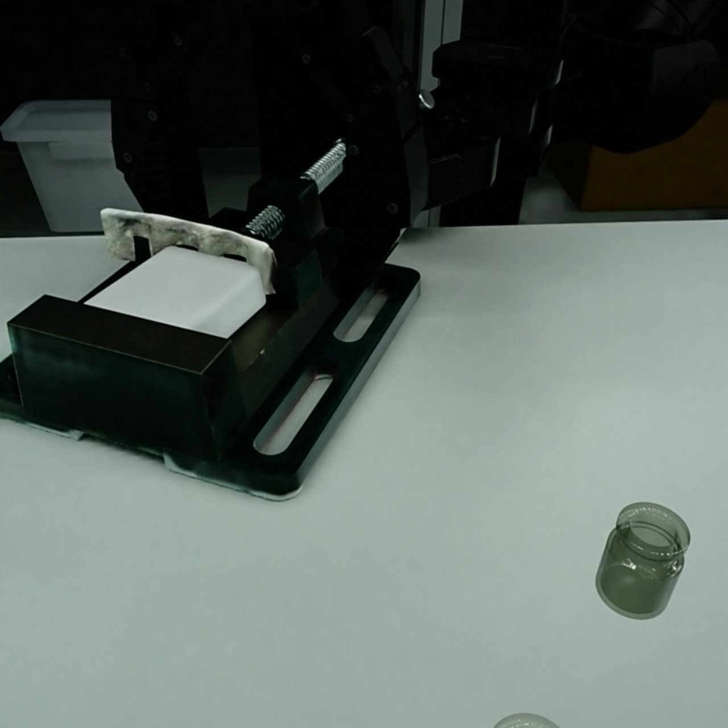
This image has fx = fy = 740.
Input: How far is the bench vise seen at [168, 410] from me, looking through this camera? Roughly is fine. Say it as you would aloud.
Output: twenty-five centimetres
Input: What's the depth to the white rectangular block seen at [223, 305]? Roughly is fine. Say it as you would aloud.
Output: twenty-seven centimetres
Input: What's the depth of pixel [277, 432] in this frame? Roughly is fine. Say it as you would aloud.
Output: twenty-eight centimetres
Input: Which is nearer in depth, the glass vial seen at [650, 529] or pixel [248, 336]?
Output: the glass vial seen at [650, 529]
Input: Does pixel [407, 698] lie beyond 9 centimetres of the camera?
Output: yes
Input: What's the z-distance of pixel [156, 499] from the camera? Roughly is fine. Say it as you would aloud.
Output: twenty-five centimetres
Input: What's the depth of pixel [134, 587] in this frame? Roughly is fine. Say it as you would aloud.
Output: twenty-two centimetres
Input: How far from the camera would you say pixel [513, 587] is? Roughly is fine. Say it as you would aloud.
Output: twenty-three centimetres
